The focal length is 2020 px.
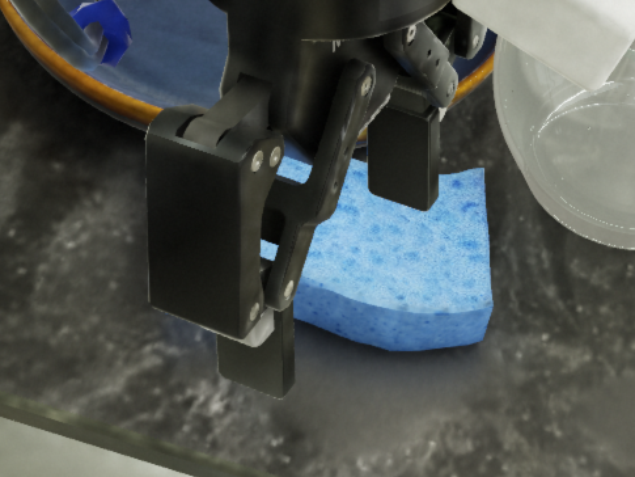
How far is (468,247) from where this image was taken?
2.389ft

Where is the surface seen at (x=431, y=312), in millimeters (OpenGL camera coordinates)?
(40, -26, -705)

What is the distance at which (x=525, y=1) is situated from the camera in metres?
0.424

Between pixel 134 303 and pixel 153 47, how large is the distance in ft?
0.396

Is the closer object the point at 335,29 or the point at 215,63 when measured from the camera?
the point at 335,29

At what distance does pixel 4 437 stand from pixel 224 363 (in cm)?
16.5

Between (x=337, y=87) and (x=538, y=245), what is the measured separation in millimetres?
257

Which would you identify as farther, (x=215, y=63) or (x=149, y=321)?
(x=215, y=63)

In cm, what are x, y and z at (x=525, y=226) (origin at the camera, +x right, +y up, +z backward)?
(7.9, 0.5, -76.8)

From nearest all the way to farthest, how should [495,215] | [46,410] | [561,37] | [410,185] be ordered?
[561,37] → [410,185] → [46,410] → [495,215]

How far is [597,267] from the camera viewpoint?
758 mm

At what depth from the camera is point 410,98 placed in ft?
1.958

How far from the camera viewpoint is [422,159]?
60.8 centimetres

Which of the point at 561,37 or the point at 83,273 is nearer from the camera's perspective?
the point at 561,37

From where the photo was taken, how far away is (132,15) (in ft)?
2.639

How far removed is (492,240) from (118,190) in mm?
142

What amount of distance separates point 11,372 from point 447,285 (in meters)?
0.155

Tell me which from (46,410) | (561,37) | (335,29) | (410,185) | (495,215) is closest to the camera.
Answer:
(561,37)

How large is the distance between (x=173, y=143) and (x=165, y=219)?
23mm

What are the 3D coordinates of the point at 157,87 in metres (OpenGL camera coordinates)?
(-0.061, 0.058, -0.778)

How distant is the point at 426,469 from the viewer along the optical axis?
0.688 meters

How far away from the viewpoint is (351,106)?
1.707 ft

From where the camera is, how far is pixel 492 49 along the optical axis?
0.790 meters
